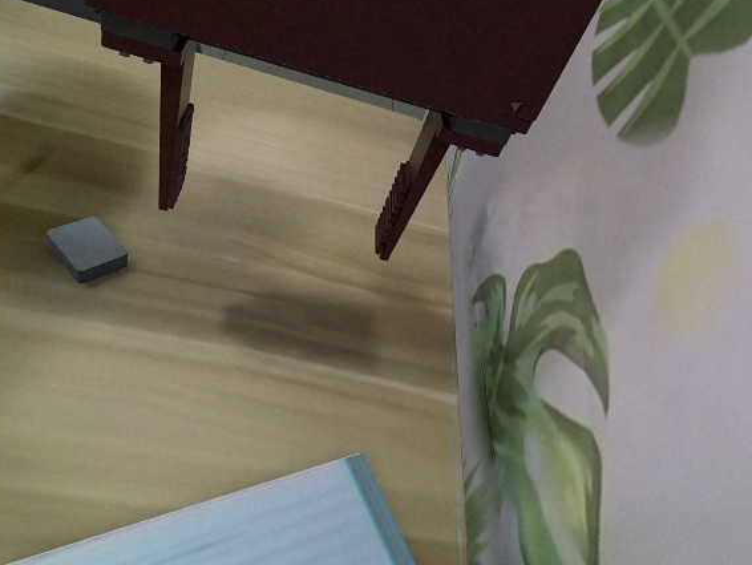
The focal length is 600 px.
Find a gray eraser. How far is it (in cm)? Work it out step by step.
Position in the image: (87, 241)
Edge pixels: (65, 267), (108, 231)
Span in pixels = √((108 - 65)² + (267 - 231)²) = 56 px
Actual span ≈ 3.0 cm
Depth = focal length · actual span / span in pixels = 600 · 3.0 / 56 = 32.1 cm
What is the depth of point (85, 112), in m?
0.423
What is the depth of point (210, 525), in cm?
24.8
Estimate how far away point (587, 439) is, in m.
0.281
